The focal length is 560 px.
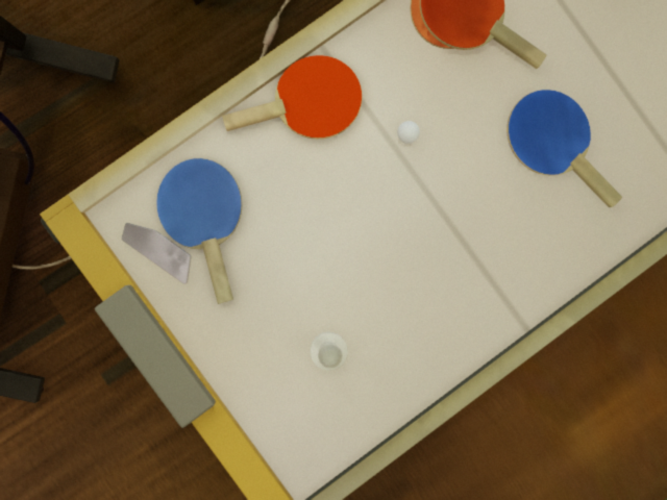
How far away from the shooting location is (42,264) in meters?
1.722

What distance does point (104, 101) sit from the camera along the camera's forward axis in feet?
5.696

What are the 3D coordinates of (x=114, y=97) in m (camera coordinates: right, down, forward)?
(-0.683, -0.475, 1.738)

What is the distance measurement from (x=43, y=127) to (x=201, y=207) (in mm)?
1041

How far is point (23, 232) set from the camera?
1.721 metres

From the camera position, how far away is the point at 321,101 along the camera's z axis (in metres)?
0.999

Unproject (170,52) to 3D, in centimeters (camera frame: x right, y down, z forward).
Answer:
(-51.0, -61.8, 174.7)

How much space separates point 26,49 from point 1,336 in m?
0.868

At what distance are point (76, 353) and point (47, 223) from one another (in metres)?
0.885

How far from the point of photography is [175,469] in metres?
1.733

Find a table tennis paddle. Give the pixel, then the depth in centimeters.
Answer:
[303, 98], 99.7 centimeters

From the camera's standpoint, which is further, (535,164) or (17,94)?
(17,94)

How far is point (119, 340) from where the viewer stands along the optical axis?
954 millimetres

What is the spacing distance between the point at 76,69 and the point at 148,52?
0.221m

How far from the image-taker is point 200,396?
0.960 metres

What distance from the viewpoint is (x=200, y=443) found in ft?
5.699

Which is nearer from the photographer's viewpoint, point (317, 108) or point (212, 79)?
point (317, 108)
